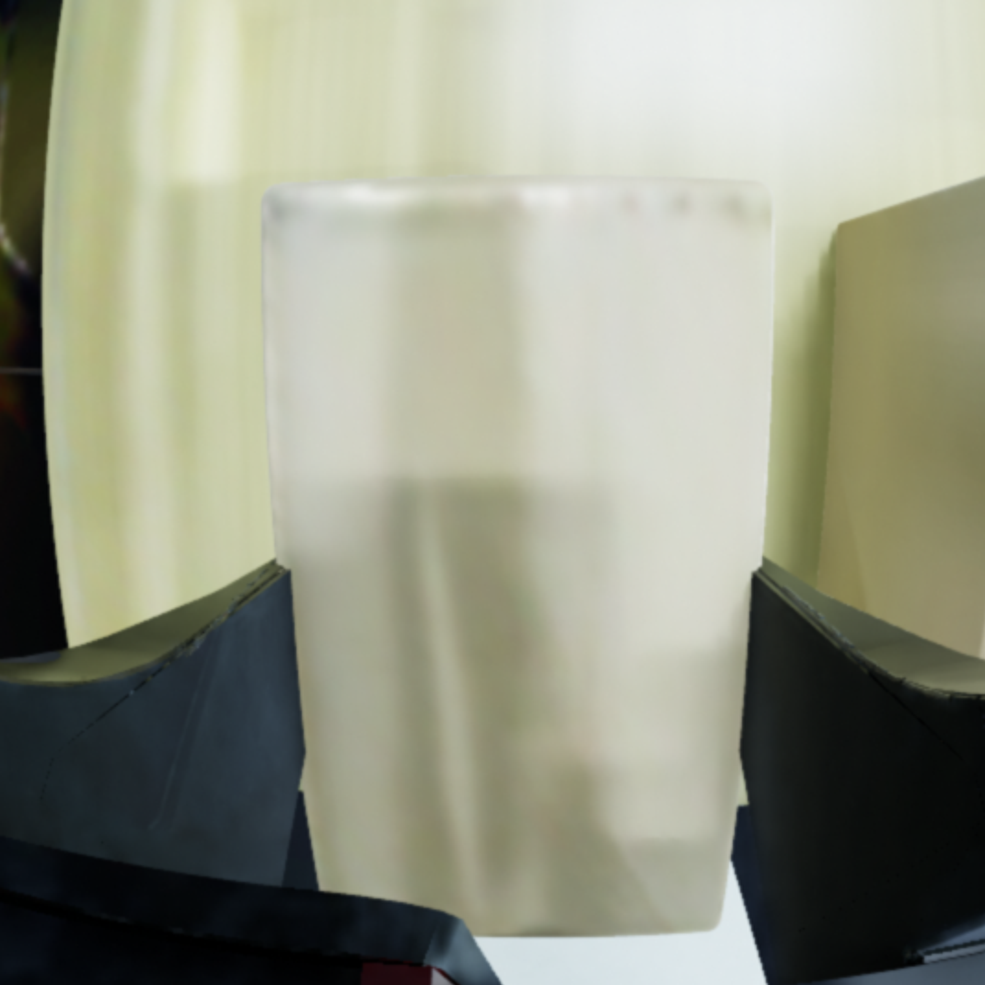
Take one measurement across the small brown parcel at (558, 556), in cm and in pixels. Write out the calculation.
True size ≈ 7.5 cm
Edge pixels: (276, 556), (761, 556)
Apparent size = 761 − 276 = 485 px
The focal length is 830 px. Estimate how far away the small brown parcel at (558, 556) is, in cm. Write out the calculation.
Distance = focal length × true size / apparent size = 830 × 7.5 / 485 = 12.8 cm
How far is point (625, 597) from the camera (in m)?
0.125
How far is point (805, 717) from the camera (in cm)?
10.0
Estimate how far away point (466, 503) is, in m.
0.123
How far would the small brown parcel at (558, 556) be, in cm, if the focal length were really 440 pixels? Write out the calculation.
Distance = focal length × true size / apparent size = 440 × 7.5 / 485 = 6.8 cm
